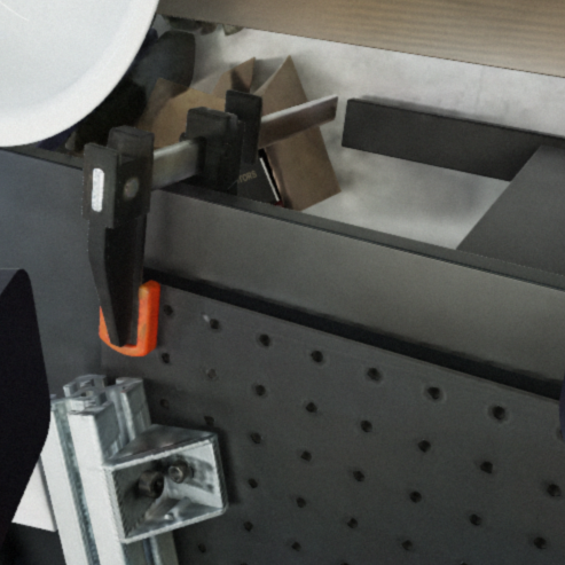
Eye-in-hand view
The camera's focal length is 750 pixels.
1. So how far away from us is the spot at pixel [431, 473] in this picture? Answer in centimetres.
30.7 centimetres.
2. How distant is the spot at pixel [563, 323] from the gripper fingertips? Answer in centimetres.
21.8 centimetres.
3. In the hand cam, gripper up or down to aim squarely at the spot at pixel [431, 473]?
Down.
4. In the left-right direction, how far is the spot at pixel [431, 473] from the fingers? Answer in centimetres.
Right: 5.9 centimetres.
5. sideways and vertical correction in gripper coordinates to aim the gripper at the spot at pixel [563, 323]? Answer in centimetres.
Right: 10.3 centimetres, down: 10.2 centimetres.
